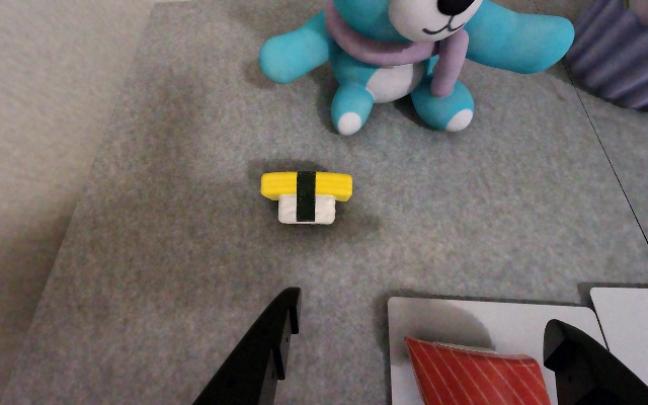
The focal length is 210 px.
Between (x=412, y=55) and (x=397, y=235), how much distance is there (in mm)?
81

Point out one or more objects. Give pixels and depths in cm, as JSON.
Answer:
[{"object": "yellow egg sushi", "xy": [317, 206], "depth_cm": 9.4}, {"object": "blue toy bear", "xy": [368, 30], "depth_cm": 8.2}]

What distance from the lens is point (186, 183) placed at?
123 mm

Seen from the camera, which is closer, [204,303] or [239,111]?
[204,303]

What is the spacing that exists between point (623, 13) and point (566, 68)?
0.030m

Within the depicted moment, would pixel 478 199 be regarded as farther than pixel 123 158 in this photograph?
No

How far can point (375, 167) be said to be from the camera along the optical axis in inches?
4.67

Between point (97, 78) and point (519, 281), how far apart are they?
287 mm

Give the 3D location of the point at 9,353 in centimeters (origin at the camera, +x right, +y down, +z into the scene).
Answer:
(-16.1, 7.8, 10.7)

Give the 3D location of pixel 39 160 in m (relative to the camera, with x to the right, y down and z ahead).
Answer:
(-0.162, -0.024, 0.119)

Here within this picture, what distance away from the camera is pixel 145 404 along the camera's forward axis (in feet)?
0.297

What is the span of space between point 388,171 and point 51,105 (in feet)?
0.666

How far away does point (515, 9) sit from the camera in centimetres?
15.0

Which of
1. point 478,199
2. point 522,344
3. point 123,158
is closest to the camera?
point 522,344

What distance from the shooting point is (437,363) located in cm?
7.3

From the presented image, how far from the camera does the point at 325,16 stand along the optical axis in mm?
97

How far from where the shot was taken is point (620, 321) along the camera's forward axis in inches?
3.42

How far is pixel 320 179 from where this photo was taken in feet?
0.309
